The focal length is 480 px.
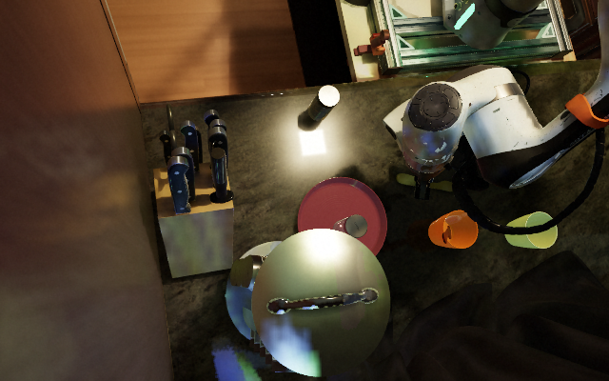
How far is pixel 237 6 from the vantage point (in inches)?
78.54

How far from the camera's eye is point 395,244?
99.0cm

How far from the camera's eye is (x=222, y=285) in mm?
901

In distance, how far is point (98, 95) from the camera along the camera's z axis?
1.445 feet

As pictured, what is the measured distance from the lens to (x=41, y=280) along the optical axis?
8.30 inches

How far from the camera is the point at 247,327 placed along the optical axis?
2.851ft

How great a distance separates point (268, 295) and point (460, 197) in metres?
0.370

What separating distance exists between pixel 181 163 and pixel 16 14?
1.221ft

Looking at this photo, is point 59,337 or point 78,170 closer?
point 59,337

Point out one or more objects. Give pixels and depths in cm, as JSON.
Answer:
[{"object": "wooden knife block", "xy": [193, 254], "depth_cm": 80.7}]

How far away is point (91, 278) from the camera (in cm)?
31.0

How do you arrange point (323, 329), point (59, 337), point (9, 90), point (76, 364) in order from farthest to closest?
point (323, 329) > point (76, 364) > point (59, 337) > point (9, 90)

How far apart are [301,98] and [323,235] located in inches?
18.26

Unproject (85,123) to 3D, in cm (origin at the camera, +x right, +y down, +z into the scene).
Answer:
(-16.5, -5.1, 35.9)

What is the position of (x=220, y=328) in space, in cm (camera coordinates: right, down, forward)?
(-15.7, 25.6, 88.7)

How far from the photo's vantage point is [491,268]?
1.028 m

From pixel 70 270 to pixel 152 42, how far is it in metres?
1.810

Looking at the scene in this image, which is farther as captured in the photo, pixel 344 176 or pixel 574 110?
pixel 344 176
